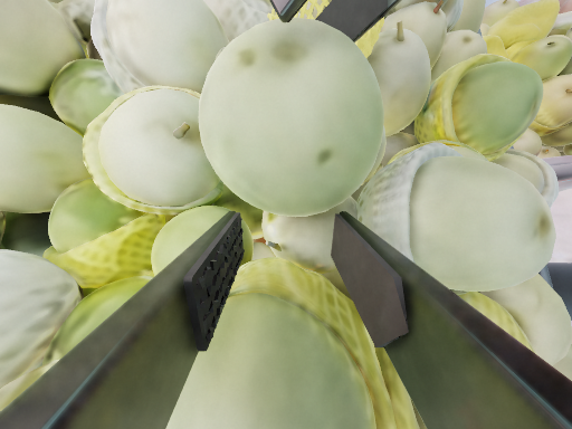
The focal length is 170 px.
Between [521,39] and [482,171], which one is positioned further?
[521,39]

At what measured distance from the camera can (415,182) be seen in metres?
0.098

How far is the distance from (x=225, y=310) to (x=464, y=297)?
0.146 metres

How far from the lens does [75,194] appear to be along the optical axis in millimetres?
128

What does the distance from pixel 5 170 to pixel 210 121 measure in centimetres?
16.3

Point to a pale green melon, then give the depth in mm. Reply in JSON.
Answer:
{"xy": [295, 80], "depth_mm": 58}

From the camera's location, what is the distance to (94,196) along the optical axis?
5.08 inches

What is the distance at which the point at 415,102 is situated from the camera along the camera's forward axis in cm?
17.1

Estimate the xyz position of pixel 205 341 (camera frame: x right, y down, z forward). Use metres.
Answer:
(-0.022, 0.034, 0.047)

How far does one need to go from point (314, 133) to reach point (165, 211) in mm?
131

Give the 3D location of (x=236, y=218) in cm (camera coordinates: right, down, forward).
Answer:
(-2.3, 0.2, 7.9)

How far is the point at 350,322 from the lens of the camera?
0.313 ft

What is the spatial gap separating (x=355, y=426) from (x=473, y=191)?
0.108 m

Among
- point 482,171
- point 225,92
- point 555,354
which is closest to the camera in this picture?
point 225,92

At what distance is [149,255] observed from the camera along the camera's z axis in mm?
144

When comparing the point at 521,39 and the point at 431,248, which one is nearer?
the point at 431,248

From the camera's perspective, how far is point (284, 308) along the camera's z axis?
0.084m

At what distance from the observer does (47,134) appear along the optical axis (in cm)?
12.9
